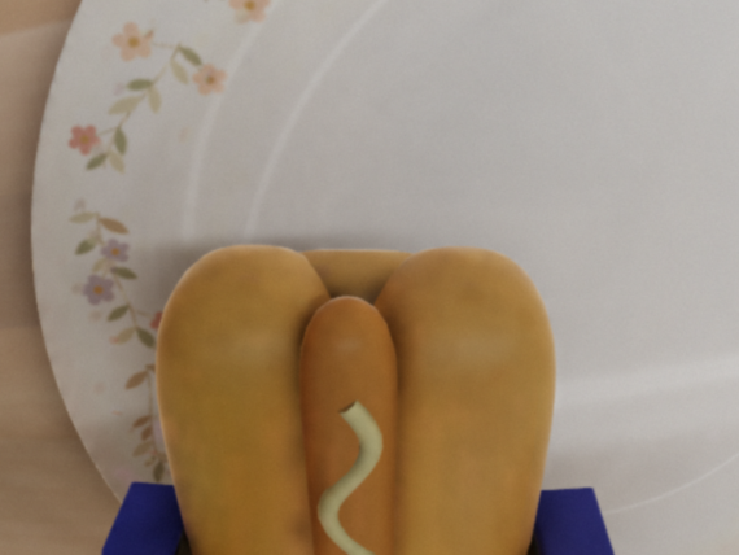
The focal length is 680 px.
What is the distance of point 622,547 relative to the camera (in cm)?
18.0

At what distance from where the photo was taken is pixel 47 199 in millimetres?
116

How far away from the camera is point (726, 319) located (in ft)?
0.492

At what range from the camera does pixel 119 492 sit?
0.484ft

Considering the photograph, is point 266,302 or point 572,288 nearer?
point 266,302

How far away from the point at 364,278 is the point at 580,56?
0.242 feet

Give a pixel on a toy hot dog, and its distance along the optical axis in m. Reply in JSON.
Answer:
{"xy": [371, 484], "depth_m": 0.074}

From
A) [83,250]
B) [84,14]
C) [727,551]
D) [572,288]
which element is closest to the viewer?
[84,14]

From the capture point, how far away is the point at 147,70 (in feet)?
0.359

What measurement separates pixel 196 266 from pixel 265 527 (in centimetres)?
3.3

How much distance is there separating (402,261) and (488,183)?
60 millimetres

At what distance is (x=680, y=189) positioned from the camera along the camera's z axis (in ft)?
0.444

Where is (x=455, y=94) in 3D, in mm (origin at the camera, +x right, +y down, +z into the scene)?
(16, -35, 127)

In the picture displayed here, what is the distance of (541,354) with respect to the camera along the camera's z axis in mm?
73

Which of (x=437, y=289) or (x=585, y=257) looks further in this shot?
(x=585, y=257)

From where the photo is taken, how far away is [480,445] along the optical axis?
0.241 feet

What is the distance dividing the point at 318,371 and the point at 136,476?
3.92 inches

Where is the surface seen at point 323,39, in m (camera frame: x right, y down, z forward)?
(-0.008, -0.042, 0.117)
